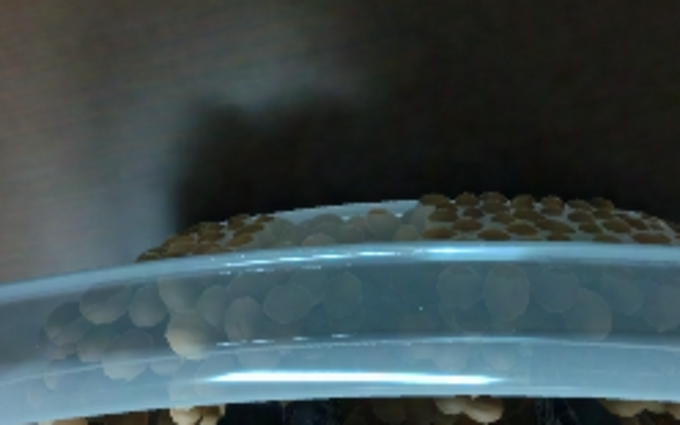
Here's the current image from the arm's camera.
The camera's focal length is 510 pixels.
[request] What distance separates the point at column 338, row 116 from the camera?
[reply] 117 millimeters
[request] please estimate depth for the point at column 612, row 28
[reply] 100 millimeters
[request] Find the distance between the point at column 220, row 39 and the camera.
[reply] 114 millimeters
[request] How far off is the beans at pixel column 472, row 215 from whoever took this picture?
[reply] 102 millimeters
